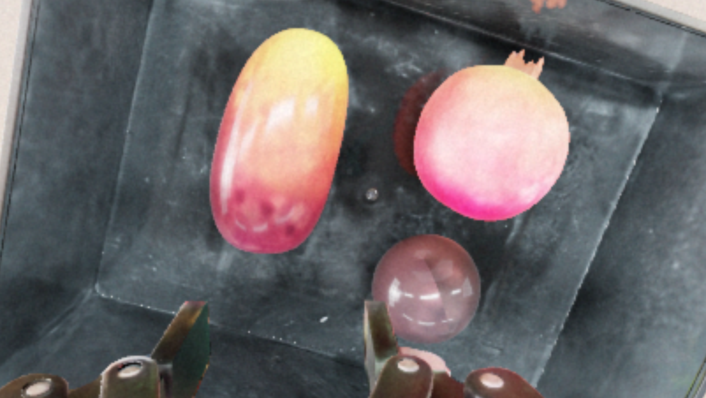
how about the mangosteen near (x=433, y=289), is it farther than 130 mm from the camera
yes

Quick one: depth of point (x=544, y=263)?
about 317 mm

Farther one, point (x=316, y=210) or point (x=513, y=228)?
point (x=513, y=228)

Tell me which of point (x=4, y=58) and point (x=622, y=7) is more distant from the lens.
point (x=4, y=58)

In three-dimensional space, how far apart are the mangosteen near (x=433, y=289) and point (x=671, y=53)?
about 157 mm

